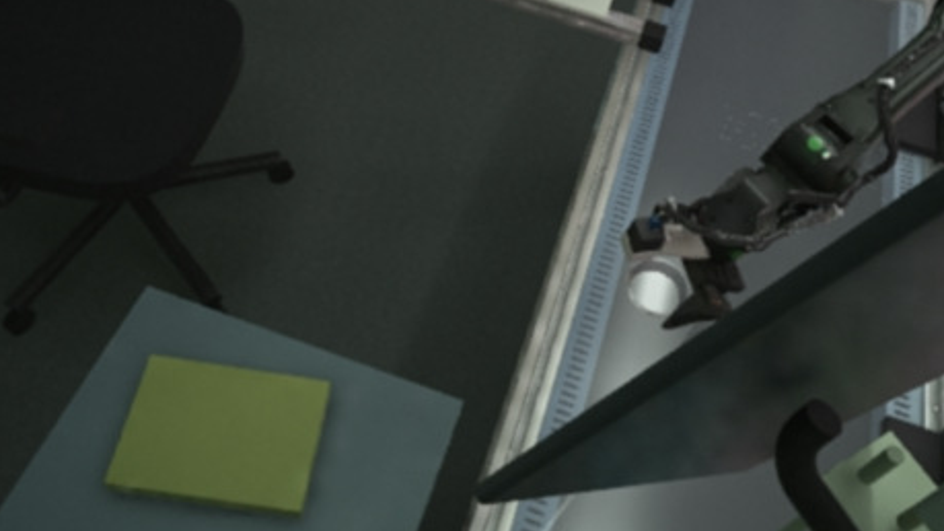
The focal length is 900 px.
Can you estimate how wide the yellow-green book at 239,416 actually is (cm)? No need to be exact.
roughly 21 cm
